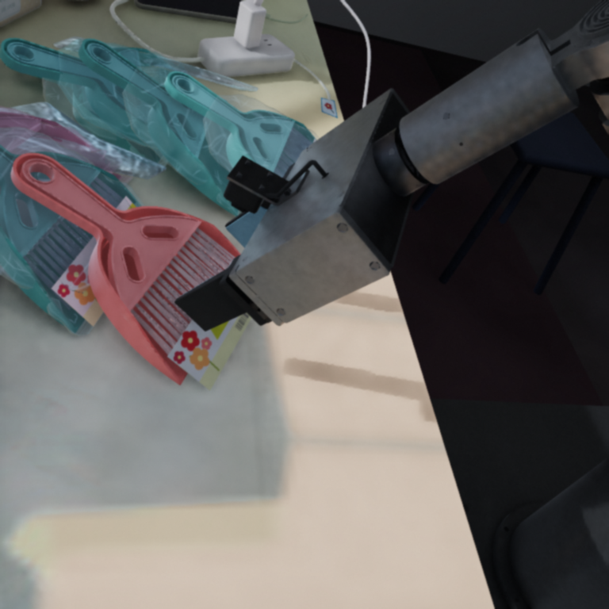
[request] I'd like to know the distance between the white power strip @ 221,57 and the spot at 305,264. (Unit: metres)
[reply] 0.503m
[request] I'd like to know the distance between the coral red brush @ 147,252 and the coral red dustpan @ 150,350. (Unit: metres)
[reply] 0.079m
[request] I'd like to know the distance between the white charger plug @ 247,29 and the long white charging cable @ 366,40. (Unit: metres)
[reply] 0.146m
